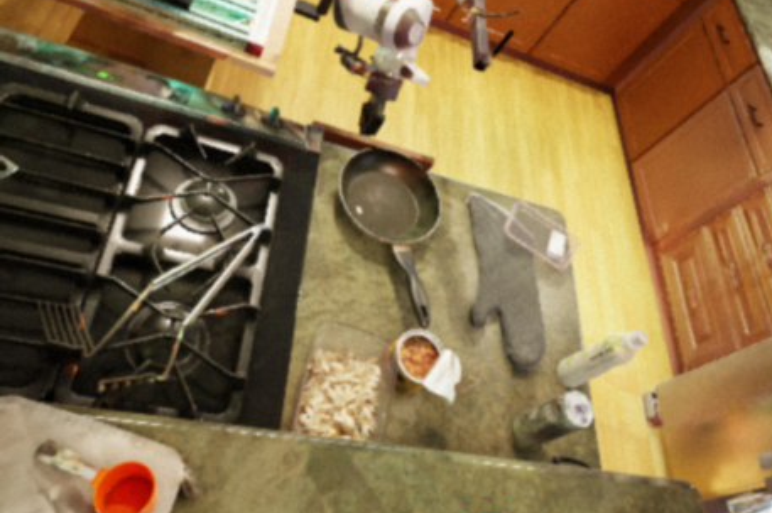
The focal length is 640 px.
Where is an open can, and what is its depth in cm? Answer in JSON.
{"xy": [416, 353], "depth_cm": 100.5}
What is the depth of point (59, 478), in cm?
60.9
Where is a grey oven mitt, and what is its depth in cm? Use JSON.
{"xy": [514, 275], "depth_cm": 122.8}
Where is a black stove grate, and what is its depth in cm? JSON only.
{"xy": [242, 274], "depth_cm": 96.4}
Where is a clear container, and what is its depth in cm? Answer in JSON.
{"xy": [321, 340], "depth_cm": 96.6}
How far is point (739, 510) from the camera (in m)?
1.044
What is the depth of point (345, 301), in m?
1.052
